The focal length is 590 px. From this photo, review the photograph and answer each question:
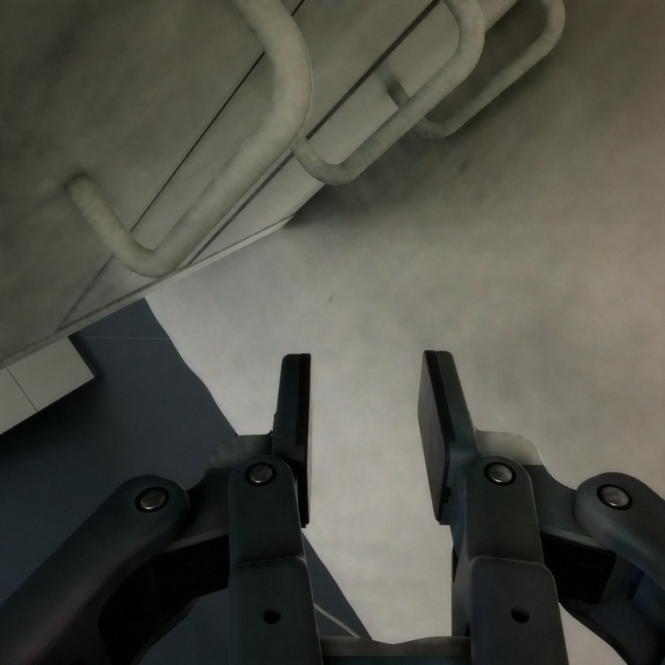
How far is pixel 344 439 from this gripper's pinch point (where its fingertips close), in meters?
0.300

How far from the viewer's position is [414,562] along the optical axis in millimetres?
465

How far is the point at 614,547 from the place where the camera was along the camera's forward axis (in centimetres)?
9.7

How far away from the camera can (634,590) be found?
0.366ft

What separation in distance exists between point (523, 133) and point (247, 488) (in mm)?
239

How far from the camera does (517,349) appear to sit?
1.095 ft

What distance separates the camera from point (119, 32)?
0.312 ft

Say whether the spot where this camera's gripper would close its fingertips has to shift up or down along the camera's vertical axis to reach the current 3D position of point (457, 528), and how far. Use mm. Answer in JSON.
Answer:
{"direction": "down", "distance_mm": 25}

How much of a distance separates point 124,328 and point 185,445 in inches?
17.65

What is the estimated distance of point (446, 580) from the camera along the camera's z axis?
17.89 inches

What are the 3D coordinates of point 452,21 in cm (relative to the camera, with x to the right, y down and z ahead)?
(4.3, -11.3, 21.4)

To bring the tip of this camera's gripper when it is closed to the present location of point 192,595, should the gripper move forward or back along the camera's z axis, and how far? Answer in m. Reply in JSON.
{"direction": "back", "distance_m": 0.044}

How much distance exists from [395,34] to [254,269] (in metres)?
0.243

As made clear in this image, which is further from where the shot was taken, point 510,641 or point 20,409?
point 20,409

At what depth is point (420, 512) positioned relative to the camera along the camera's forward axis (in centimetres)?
43.6

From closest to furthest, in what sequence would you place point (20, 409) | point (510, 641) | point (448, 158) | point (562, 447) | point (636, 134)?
point (510, 641)
point (636, 134)
point (448, 158)
point (562, 447)
point (20, 409)

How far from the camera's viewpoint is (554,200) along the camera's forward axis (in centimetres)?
28.7

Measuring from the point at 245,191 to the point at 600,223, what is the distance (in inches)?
8.92

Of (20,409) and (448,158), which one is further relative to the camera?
(20,409)

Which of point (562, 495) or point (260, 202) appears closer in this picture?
point (562, 495)

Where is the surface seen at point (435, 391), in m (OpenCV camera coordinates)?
(0.023, 0.013, 0.130)

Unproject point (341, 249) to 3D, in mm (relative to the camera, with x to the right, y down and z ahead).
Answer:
(5, -52, 368)

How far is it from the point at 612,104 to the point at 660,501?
21.2cm

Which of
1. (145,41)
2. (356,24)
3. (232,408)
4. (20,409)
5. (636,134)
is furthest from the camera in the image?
(20,409)

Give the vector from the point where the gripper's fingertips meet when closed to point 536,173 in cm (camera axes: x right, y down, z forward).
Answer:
(9.0, -9.0, 13.4)

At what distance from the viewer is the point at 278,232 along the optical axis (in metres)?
0.389

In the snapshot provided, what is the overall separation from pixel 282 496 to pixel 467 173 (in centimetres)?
24.2
